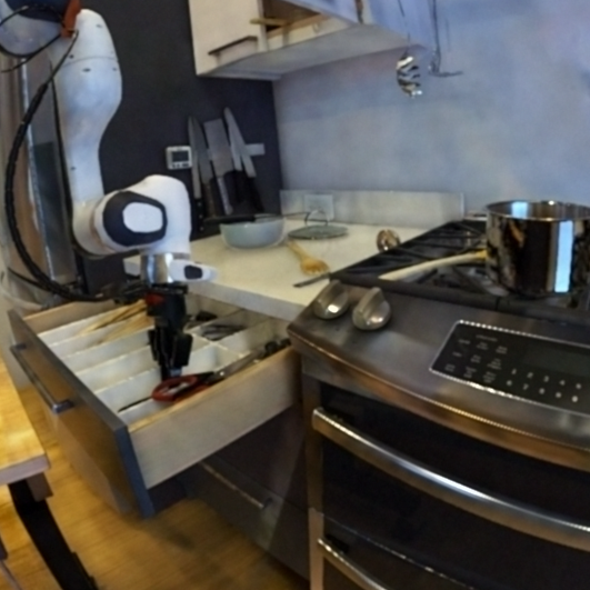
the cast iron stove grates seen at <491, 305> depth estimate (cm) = 51.5
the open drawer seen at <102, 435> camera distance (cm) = 49.6
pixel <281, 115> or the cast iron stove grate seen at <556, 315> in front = cast iron stove grate seen at <556, 315>
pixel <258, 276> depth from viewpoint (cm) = 85.9
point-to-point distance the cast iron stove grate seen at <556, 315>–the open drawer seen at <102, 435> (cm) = 57.8
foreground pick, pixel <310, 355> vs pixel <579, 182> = pixel <310, 355>
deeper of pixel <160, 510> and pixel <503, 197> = pixel <160, 510>
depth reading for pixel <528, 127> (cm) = 90.9
